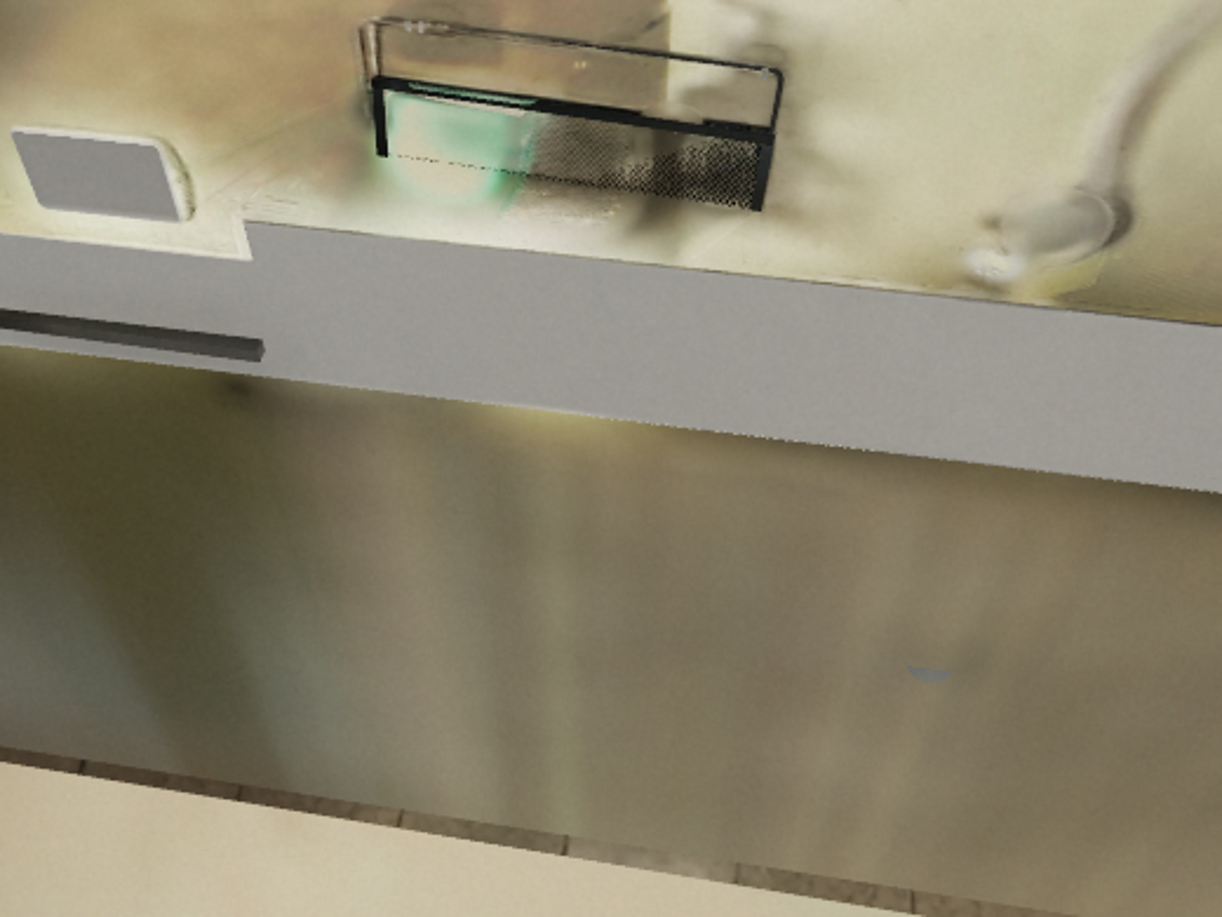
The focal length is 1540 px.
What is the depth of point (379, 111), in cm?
100.4
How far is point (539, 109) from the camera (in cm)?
97.7
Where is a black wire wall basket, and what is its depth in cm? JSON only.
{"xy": [539, 106], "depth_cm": 97.6}
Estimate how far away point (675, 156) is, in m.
0.992
